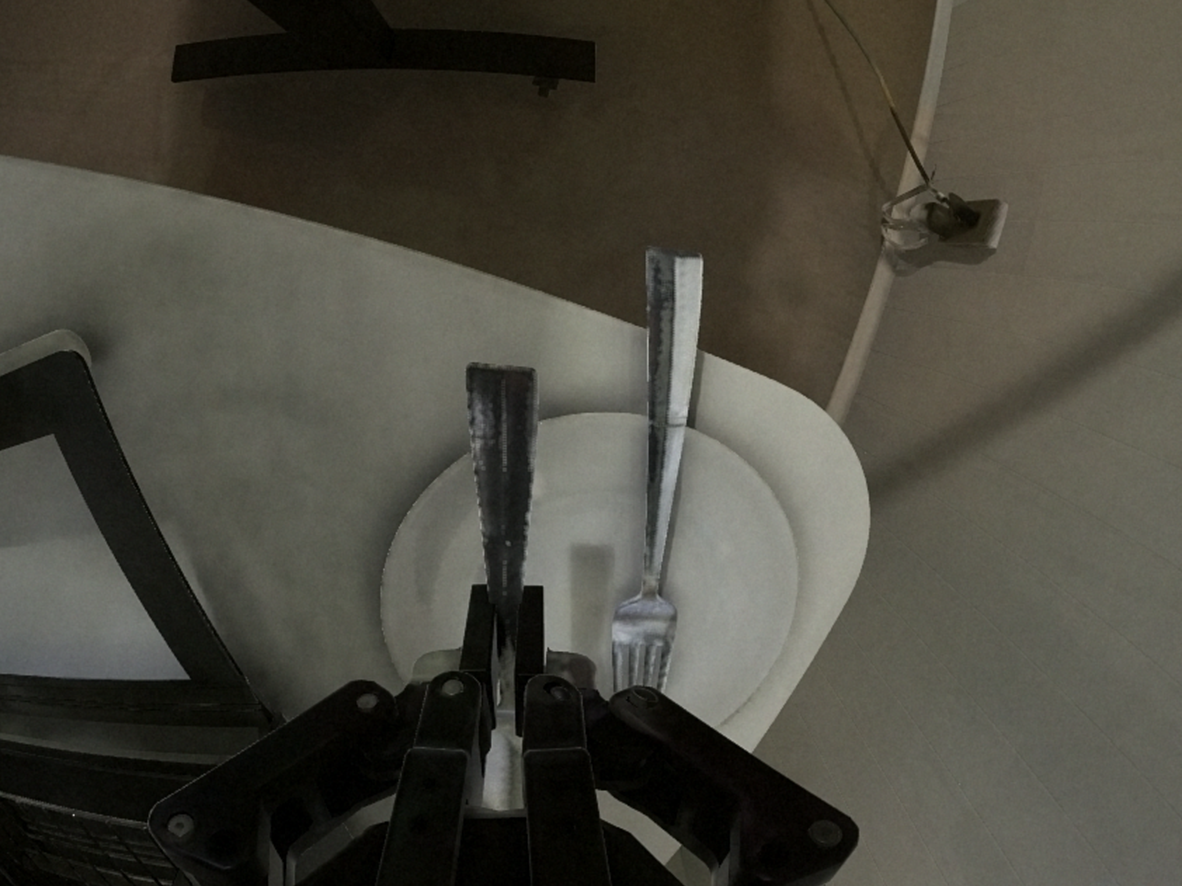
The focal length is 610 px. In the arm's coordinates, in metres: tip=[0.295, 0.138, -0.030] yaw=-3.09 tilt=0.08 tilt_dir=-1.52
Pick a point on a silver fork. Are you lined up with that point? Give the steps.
Silver fork: pixel (677, 327)
Going straight down, the gripper lands at: (511, 520)
Gap right in the image ≈ 0.056 m
Gap up in the image ≈ 0.075 m
Image right, in the arm's axes = (cos(yaw), sin(yaw)) = (cos(-3.09), sin(-3.09)) = (-0.999, -0.052)
Image up, in the arm's axes = (-sin(yaw), cos(yaw)) = (0.052, -0.999)
Move = gap right × image right + gap up × image up = 0.056 × (-0.999, -0.052) + 0.075 × (0.052, -0.999) = (-0.052, -0.078) m
Goal = tip + move = (0.295, 0.138) + (-0.052, -0.078) = (0.243, 0.060) m
Distance to move = √((-0.052)² + (-0.078)²) = 0.094 m
Lined up (within 0.02 m)? 0.094 ≥ 0.02, so no
